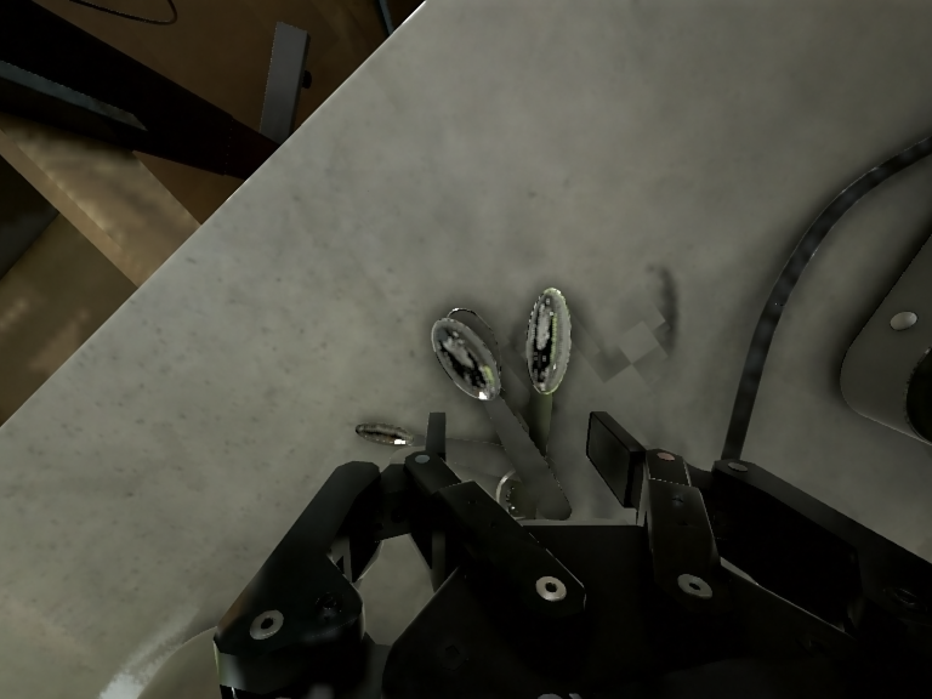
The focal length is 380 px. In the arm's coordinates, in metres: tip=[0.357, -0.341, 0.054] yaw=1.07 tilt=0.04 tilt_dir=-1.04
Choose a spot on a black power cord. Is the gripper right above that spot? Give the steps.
Black power cord: at (822, 226)
Spot straight below the gripper: (508, 412)
Offset right in the image ≈ 0.134 m
Offset up in the image ≈ 0.088 m
Image right, in the arm's axes = (cos(yaw), sin(yaw)) = (cos(1.07), sin(1.07)) = (0.480, 0.877)
Image up, in the arm's axes = (-sin(yaw), cos(yaw)) = (-0.877, 0.480)
Move = offset right × image right + offset up × image up = 0.134 × (0.480, 0.877) + 0.088 × (-0.877, 0.480) = (-0.013, 0.160) m
Target = tip + move = (0.357, -0.341) + (-0.013, 0.160) = (0.344, -0.181) m
Length of the move = √((-0.013)² + 0.160²) = 0.161 m
Lined up (within 0.02 m)? 0.161 ≥ 0.02, so no
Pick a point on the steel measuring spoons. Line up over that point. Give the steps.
Steel measuring spoons: at (459, 342)
Spot straight below the gripper: (508, 412)
Offset right in the image ≈ -0.024 m
Offset up in the image ≈ 0.034 m
Image right, in the arm's axes = (cos(yaw), sin(yaw)) = (cos(1.07), sin(1.07)) = (0.480, 0.877)
Image up, in the arm's axes = (-sin(yaw), cos(yaw)) = (-0.877, 0.480)
Move = offset right × image right + offset up × image up = -0.024 × (0.480, 0.877) + 0.034 × (-0.877, 0.480) = (-0.041, -0.005) m
Target = tip + move = (0.357, -0.341) + (-0.041, -0.005) = (0.316, -0.346) m
Length of the move = √((-0.041)² + (-0.005)²) = 0.041 m
Lined up before the move (within 0.02 m)? 0.041 ≥ 0.02, so no
